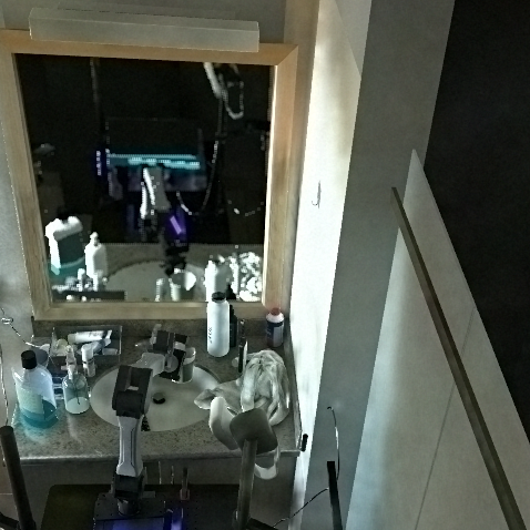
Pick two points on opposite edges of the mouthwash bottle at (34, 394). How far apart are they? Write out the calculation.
Real size ~ 11.2 cm
Edge pixels: (17, 398), (54, 391)
Size in the image = sqrt((54 - 17)**2 + (398 - 391)**2) = 38 px
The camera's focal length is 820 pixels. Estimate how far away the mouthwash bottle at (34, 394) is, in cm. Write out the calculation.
Depth = focal length * real size / size in the image = 820 * 11.2 / 38 = 241.7 cm
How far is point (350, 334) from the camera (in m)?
2.063
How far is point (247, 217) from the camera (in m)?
2.667
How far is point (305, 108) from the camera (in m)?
2.443
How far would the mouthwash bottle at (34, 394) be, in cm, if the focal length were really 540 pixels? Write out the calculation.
Depth = focal length * real size / size in the image = 540 * 11.2 / 38 = 159.2 cm
